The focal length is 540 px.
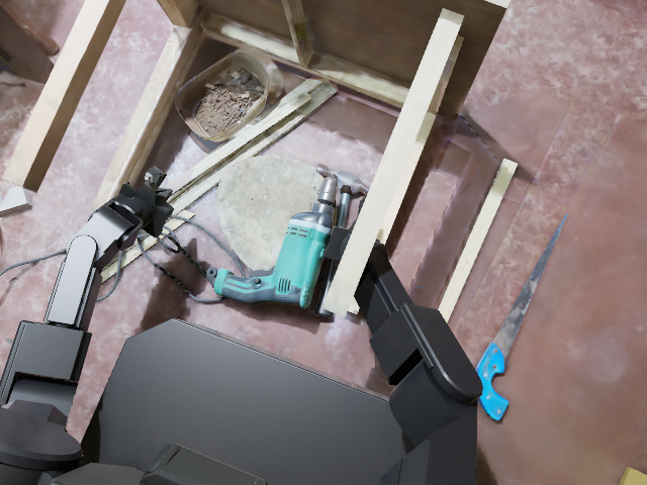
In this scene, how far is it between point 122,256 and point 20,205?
27.1cm

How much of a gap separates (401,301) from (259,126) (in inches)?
23.58

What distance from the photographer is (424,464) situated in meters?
0.605

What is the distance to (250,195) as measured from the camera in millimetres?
1202

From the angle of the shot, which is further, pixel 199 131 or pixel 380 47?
pixel 199 131

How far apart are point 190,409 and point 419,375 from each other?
1.330 ft

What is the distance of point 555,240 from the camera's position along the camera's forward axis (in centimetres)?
120.5

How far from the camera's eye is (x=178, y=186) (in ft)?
4.029

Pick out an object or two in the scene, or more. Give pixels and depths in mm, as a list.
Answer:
- plastic tub [203,85]: 1271 mm
- saw [487,398]: 1124 mm
- grey drill cord [210,278]: 1192 mm
- light wooden slat [499,188]: 1231 mm
- green corded power drill [310,245]: 1097 mm

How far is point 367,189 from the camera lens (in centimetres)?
121.9

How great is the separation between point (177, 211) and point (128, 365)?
16.48 inches

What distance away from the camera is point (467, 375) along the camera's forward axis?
75.5cm

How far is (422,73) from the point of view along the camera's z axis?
0.858 m

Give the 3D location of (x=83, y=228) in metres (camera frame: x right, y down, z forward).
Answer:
(-0.404, -0.023, 0.908)

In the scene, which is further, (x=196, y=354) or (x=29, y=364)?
(x=196, y=354)

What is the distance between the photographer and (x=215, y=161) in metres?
1.238

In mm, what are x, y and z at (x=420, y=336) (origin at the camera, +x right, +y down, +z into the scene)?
(139, 136, 775)
